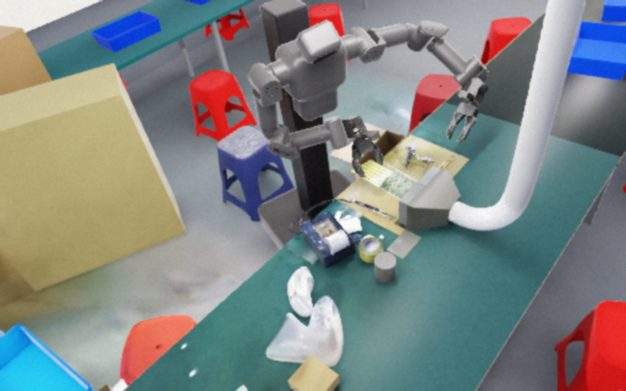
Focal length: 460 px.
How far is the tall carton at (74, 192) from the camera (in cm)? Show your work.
Physical size ≈ 111.6 cm
Endpoints: (34, 86), (103, 265)
Apparent size = sqrt((103 - 34)^2 + (265 - 86)^2) = 192 px
Distance from the camera = focal length * physical size / apparent size = 460 * 111.6 / 192 = 267.4 cm
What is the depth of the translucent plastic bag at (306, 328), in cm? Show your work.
Physical size ≈ 21.0 cm
Endpoints: (281, 326), (342, 332)
Apparent size = sqrt((342 - 281)^2 + (332 - 326)^2) = 61 px
Distance from the camera = focal length * physical size / apparent size = 460 * 21.0 / 61 = 158.4 cm
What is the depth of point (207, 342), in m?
1.588
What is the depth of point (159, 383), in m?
1.503
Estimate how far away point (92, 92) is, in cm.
238.5
